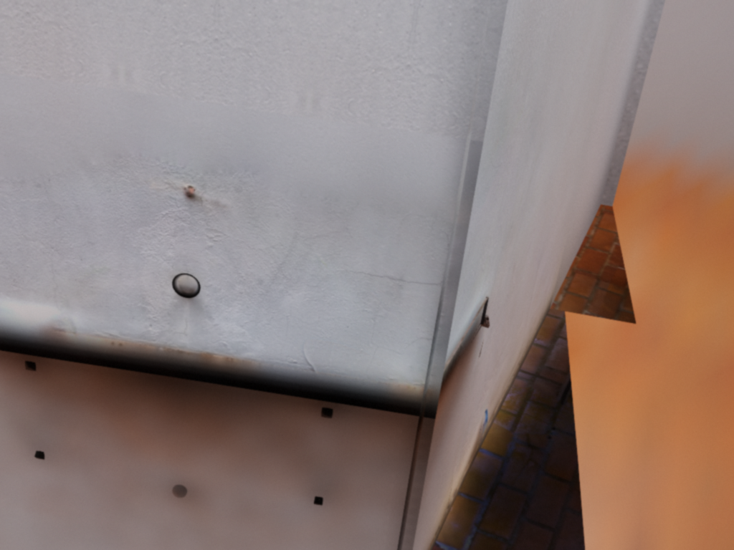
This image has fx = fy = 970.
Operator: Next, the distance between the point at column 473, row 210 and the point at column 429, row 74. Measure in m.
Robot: 0.42
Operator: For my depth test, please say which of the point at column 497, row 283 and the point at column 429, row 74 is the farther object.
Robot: point at column 497, row 283
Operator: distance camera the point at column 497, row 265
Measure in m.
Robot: 2.88
